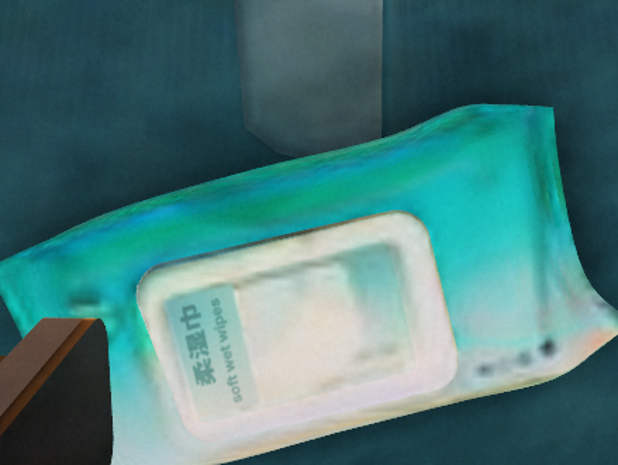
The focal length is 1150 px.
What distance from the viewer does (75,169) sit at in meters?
0.442

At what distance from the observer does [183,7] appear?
41.9cm

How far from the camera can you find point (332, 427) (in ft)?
1.375

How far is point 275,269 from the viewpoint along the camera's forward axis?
1.288 feet

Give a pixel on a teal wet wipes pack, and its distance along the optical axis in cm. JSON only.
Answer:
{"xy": [221, 367], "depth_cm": 40.6}

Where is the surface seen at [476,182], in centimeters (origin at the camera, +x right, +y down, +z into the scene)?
(5.6, -1.7, 37.9)

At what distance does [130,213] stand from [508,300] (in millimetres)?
139

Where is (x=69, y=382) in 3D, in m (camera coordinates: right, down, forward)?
(-0.027, 0.017, 0.135)

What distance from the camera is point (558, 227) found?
400 mm

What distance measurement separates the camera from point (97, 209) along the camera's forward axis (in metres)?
0.446

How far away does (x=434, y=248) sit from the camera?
38.7 centimetres

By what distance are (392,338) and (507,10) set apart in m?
0.124

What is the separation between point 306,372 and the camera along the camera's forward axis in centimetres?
40.3
